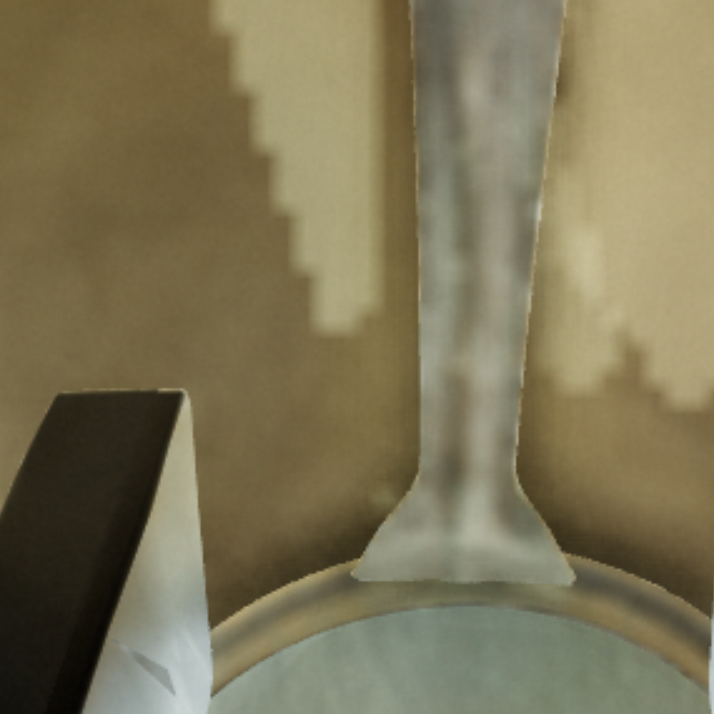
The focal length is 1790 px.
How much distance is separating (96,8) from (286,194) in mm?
23

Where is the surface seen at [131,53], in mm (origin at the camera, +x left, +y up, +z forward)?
(20, 27, 159)

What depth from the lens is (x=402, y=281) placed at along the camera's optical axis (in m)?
0.165

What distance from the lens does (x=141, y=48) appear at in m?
0.158

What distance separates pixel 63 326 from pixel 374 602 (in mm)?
39

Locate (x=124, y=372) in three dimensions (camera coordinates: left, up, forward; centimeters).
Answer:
(2.2, -0.1, 17.0)

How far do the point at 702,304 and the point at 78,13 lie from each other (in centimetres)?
6.2

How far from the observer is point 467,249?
15.5 cm

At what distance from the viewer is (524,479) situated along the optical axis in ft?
0.564

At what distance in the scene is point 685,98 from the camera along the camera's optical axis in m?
0.157

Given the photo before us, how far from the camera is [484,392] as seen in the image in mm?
160

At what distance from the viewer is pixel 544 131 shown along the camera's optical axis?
5.94 inches

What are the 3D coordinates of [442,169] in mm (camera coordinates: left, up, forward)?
(-7, 16, 153)

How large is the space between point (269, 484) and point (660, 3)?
2.31 inches

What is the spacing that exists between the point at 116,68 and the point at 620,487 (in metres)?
0.061

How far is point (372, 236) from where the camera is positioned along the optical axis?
16.4 cm

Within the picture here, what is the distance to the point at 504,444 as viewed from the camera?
16.2 cm
